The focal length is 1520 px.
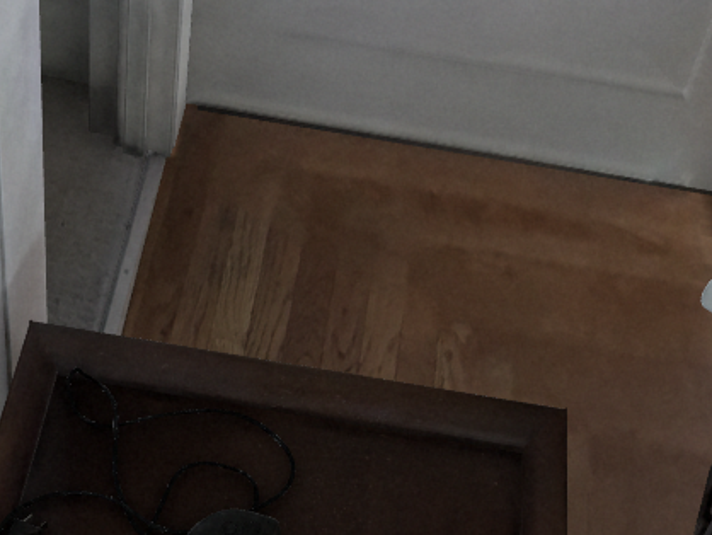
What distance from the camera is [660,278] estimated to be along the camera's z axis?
2.289 meters

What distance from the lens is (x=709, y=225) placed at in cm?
237.8

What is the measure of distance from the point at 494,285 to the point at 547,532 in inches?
44.10

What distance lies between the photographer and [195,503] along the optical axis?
3.701 feet

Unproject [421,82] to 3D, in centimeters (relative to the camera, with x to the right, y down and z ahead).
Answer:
(9.6, -27.7, 232.2)

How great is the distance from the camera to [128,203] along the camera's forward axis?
7.354 ft

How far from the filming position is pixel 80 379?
3.905 ft

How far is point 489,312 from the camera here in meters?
2.198

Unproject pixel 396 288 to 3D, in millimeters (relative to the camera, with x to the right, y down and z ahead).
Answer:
(56, 31, 2205)

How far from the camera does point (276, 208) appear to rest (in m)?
2.283

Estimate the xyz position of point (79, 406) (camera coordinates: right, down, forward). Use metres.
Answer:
(-0.215, 0.108, 1.172)

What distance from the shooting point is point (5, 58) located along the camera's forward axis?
108.8cm

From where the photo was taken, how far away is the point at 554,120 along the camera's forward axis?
2.348 metres
